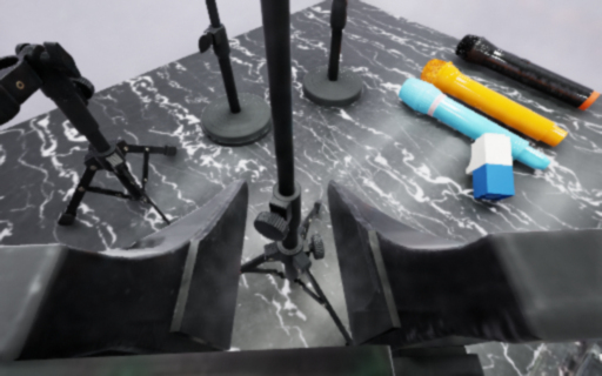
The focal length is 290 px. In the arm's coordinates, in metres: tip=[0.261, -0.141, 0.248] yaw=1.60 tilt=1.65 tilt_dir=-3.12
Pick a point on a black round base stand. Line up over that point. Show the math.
Black round base stand: pixel (240, 121)
Going straight down, the gripper lands at: (292, 297)
Gap right in the image: about -0.072 m
Gap up in the image: about 0.257 m
Image right, in the arm's axes = (cos(yaw), sin(yaw)) = (cos(1.60), sin(1.60)) = (-0.029, 1.000)
Image up, in the arm's axes = (-sin(yaw), cos(yaw)) = (-1.000, -0.029)
Move = gap right * image right + gap up * image up = -0.072 * (-0.029, 1.000) + 0.257 * (-1.000, -0.029) = (-0.255, -0.079) m
Goal = tip + move = (0.261, -0.141) + (-0.255, -0.079) = (0.006, -0.220) m
Distance to move = sqrt((-0.255)^2 + (-0.079)^2) = 0.267 m
Lined up already (within 0.02 m)? 0.267 >= 0.02, so no
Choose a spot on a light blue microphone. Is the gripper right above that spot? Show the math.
Light blue microphone: pixel (468, 123)
Going straight down, the gripper lands at: (292, 297)
Gap right in the image: about 0.269 m
Gap up in the image: about 0.232 m
Image right, in the arm's axes = (cos(yaw), sin(yaw)) = (cos(1.60), sin(1.60)) = (-0.029, 1.000)
Image up, in the arm's axes = (-sin(yaw), cos(yaw)) = (-1.000, -0.029)
Move = gap right * image right + gap up * image up = 0.269 * (-0.029, 1.000) + 0.232 * (-1.000, -0.029) = (-0.240, 0.262) m
Goal = tip + move = (0.261, -0.141) + (-0.240, 0.262) = (0.021, 0.121) m
Distance to move = sqrt((-0.240)^2 + 0.262^2) = 0.355 m
Lined up (within 0.02 m)? 0.355 >= 0.02, so no
